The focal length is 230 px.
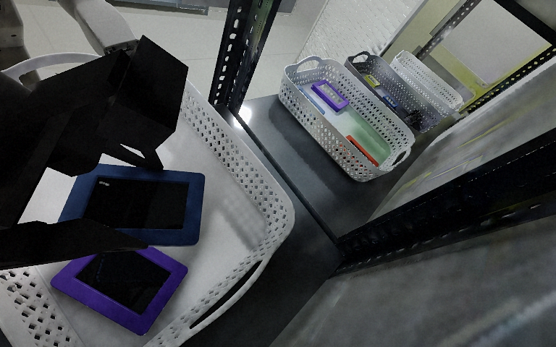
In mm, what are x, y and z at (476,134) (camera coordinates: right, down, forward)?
(575, -112, 652)

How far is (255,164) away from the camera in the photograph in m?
0.330

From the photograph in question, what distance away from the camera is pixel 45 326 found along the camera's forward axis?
7.27 inches

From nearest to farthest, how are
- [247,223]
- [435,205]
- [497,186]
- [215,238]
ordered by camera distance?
[497,186] < [435,205] < [215,238] < [247,223]

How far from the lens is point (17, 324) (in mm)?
164

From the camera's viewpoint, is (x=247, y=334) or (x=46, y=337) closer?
(x=46, y=337)

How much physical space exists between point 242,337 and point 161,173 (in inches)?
8.27

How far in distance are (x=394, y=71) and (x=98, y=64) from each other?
0.955 metres

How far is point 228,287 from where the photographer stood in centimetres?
24.6

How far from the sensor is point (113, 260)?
0.808ft

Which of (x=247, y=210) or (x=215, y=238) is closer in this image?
(x=215, y=238)

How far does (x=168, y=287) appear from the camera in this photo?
0.252 m

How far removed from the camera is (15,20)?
0.384 metres

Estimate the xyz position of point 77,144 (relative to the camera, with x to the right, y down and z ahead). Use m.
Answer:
(-0.111, -0.016, 0.124)

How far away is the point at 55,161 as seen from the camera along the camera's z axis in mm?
121

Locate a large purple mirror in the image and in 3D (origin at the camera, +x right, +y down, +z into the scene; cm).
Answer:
[129, 291], at (-15.7, 12.5, 23.8)

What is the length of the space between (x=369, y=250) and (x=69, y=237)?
34.1 centimetres
